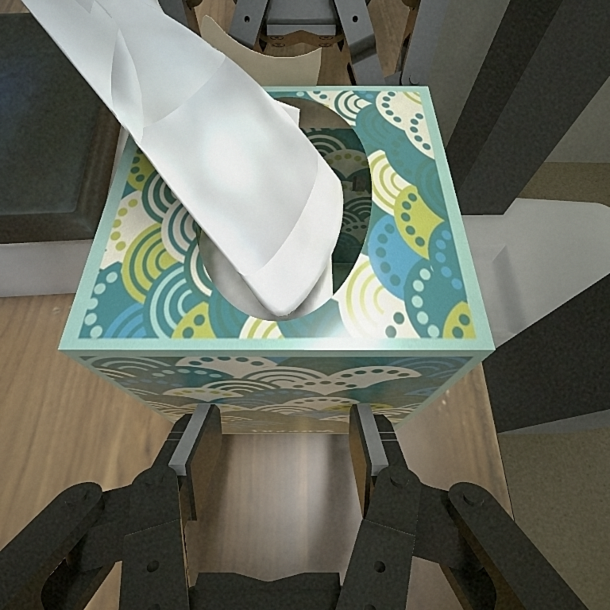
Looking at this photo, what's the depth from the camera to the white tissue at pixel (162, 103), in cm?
Roughly 8.1 cm.

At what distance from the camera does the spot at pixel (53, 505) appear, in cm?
Estimated at 9.7 cm.

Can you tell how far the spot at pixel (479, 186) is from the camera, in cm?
It's about 81.2 cm away.

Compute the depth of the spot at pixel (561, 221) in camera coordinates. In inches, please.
Depth: 35.3 in.

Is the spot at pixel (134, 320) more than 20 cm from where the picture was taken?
Nope

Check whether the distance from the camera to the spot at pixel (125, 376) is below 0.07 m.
Nope

